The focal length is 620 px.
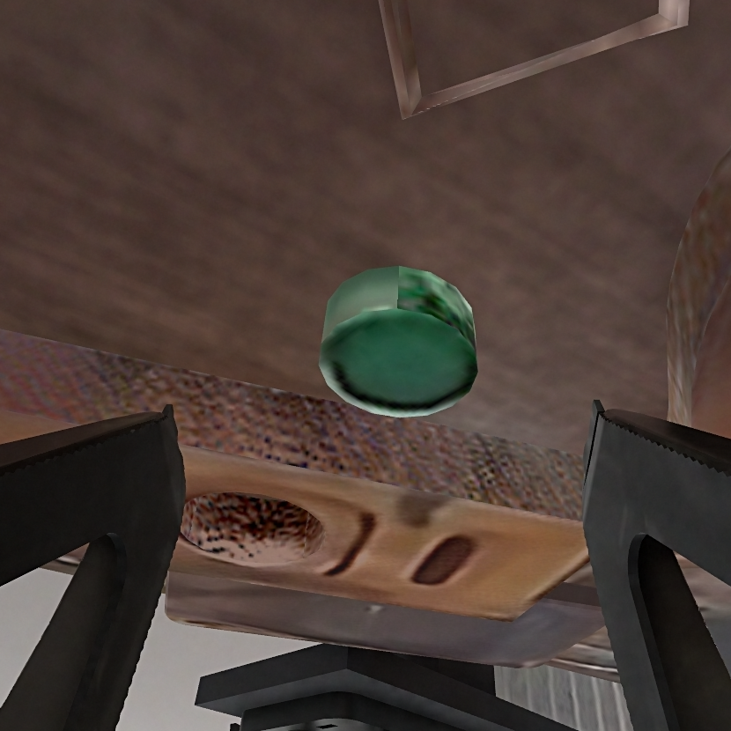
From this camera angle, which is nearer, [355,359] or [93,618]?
[93,618]

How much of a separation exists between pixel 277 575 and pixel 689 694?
118mm

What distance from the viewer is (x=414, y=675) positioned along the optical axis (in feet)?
0.830

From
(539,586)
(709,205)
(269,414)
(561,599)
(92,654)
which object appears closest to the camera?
(92,654)

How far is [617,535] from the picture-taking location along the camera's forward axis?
67 mm

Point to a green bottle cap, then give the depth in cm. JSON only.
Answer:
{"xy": [405, 338], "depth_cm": 10.5}

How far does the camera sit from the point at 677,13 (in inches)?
2.83

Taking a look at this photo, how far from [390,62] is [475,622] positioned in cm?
18.1

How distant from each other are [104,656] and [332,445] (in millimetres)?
67

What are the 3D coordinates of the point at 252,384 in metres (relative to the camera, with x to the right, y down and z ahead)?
(-0.024, 0.004, 0.132)

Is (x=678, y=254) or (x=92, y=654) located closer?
(x=92, y=654)

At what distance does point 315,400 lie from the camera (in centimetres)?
13.4

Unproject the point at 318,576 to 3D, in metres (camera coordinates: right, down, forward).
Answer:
(-0.012, 0.055, 0.159)

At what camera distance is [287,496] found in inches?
5.13

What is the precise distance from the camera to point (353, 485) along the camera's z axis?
0.412 ft

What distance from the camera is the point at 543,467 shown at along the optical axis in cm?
13.8

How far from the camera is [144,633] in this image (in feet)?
0.240

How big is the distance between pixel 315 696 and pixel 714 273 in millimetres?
236
